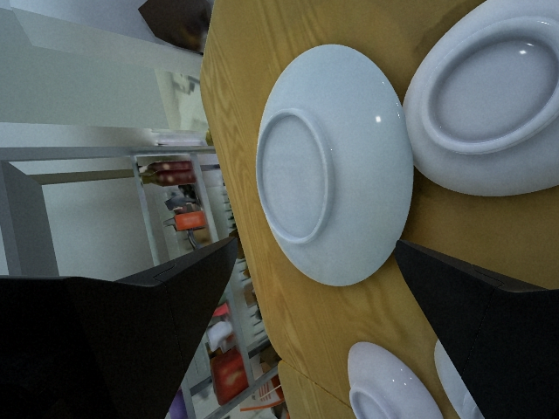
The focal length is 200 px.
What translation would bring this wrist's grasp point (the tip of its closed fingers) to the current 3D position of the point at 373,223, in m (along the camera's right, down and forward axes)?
(0.048, -0.011, 0.030)

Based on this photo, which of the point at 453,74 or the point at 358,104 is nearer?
the point at 453,74

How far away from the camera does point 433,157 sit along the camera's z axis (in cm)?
10.2

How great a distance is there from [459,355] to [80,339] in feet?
0.348

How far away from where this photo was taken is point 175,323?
0.068m

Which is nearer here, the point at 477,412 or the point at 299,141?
the point at 477,412

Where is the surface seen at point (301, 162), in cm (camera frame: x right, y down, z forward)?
(2.4, -4.3, 18.3)

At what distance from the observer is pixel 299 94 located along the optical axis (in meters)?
0.179

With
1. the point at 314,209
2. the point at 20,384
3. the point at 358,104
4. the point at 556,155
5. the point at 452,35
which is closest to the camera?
the point at 20,384

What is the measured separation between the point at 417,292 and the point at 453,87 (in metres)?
0.096

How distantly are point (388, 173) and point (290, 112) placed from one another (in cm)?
10.0

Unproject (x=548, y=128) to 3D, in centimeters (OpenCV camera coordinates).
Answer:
(10.4, -3.1, 6.5)

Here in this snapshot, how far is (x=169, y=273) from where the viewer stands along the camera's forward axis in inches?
2.70

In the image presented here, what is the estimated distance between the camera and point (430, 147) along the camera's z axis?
101 mm

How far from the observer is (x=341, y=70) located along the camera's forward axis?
0.144 m

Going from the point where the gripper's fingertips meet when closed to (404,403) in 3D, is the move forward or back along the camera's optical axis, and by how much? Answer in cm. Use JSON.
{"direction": "forward", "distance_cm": 4.0}

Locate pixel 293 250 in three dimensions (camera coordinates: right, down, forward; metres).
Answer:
(0.020, 0.046, 0.234)

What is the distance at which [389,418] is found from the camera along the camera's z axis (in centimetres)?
14.9

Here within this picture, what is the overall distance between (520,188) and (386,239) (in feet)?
0.238

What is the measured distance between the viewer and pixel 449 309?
0.067 metres

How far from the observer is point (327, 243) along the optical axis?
17.8 cm

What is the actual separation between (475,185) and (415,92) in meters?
0.061

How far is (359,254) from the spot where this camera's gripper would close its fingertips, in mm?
66

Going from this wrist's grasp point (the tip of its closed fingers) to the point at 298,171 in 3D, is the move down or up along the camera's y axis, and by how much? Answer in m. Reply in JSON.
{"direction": "up", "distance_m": 0.057}

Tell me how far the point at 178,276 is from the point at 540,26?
0.483ft

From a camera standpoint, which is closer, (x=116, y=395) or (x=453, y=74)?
(x=116, y=395)

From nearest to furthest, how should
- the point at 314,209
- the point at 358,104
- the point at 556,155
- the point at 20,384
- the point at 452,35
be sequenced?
1. the point at 20,384
2. the point at 556,155
3. the point at 452,35
4. the point at 358,104
5. the point at 314,209
